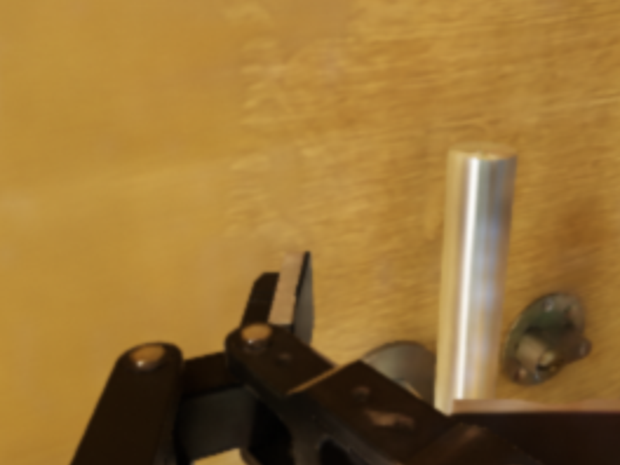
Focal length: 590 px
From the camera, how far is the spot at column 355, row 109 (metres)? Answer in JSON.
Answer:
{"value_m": 0.193}
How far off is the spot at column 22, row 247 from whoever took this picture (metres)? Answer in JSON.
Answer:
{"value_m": 0.173}
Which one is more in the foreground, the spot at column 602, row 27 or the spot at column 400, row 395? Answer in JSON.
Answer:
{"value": "spot at column 400, row 395"}
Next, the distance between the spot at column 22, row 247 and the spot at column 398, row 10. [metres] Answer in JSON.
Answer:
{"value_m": 0.133}
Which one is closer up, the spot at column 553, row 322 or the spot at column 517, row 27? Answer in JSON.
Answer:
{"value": "spot at column 517, row 27"}
